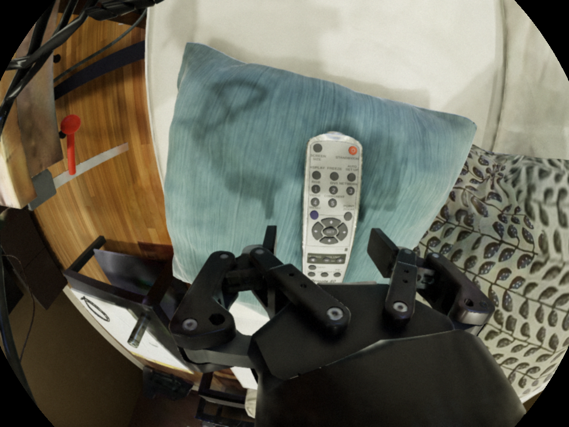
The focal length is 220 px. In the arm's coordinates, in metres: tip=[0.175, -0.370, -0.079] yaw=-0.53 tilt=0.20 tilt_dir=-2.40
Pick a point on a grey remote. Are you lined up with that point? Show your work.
Grey remote: pixel (325, 202)
Where the gripper would land: (322, 229)
Offset right in the picture ≈ 0.002 m
Offset up in the picture ≈ 0.021 m
Picture right, in the arm's axes = (cos(yaw), sin(yaw)) = (cos(-0.53), sin(-0.53)) = (0.863, -0.506)
Picture up, in the arm's axes = (-sin(yaw), cos(yaw)) = (0.506, 0.863)
Move = offset right × picture right + offset up × picture up = 0.002 × (0.863, -0.506) + 0.021 × (0.506, 0.863) = (0.012, 0.017) m
New position = tip + move = (0.175, -0.370) + (0.012, 0.017) = (0.187, -0.353) m
Distance to move = √(0.012² + 0.017²) = 0.021 m
Lined up (within 0.02 m)? 0.021 ≥ 0.02, so no
